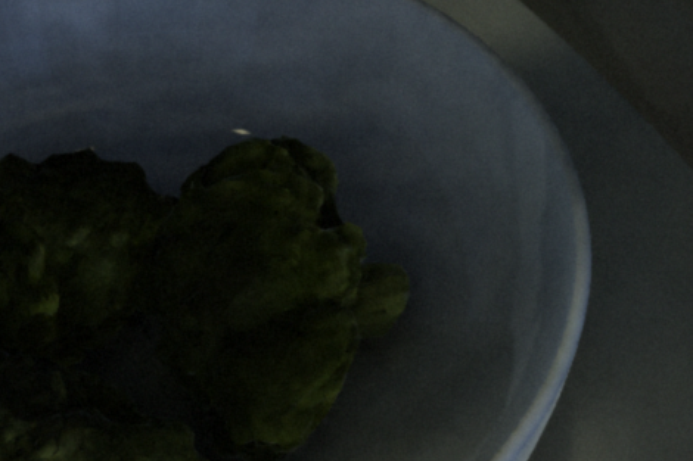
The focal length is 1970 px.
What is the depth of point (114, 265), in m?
0.378
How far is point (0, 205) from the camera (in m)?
0.377
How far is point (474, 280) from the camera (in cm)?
38.9
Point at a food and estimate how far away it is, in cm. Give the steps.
Pixel: (254, 330)
Edge pixels: (162, 364), (362, 232)
Size in the image = √((362 - 162)² + (364 - 232)²) = 240 px
Real size ≈ 4.4 cm
Depth = focal length × real size / size in the image = 1970 × 4.4 / 240 = 36.1 cm
